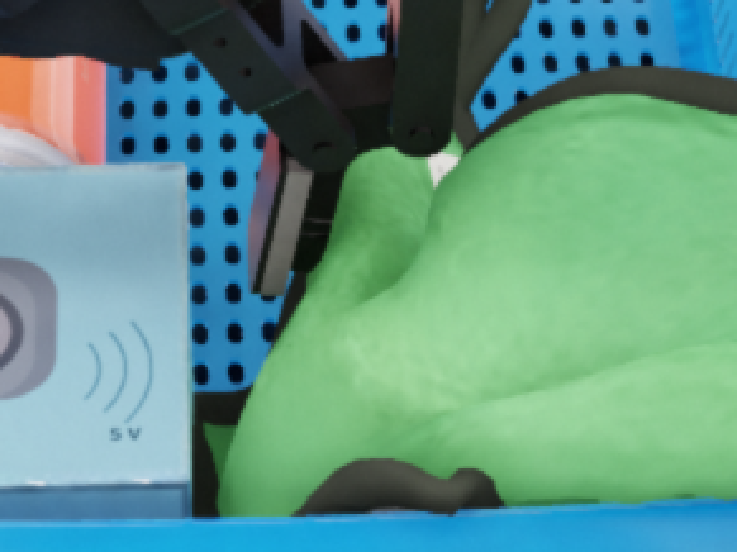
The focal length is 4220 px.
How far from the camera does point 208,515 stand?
81.0cm

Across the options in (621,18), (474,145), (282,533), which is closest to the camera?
(282,533)

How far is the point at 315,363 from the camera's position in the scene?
0.787 m

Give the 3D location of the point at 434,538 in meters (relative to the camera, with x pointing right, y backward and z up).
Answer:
(0.012, -0.748, -0.046)

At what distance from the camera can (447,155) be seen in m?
0.858

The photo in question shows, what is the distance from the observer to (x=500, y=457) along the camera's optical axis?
755 millimetres

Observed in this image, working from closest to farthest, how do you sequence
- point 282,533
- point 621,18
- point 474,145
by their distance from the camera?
point 282,533 < point 474,145 < point 621,18

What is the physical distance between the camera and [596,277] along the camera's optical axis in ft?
2.542

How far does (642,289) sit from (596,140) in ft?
0.125

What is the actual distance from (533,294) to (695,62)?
0.220m

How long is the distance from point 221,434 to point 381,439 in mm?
98

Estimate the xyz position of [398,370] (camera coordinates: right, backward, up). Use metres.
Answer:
(0.006, -0.771, -0.017)

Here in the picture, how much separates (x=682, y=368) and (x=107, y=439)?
0.118 m

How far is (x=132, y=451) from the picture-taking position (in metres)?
0.796

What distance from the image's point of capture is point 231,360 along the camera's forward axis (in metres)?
0.912

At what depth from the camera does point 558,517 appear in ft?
2.465

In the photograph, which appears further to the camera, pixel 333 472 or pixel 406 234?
pixel 406 234

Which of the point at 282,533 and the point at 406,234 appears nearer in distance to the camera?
the point at 282,533

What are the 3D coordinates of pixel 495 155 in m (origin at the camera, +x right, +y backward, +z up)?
(0.024, -0.801, 0.023)

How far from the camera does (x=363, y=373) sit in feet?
2.549
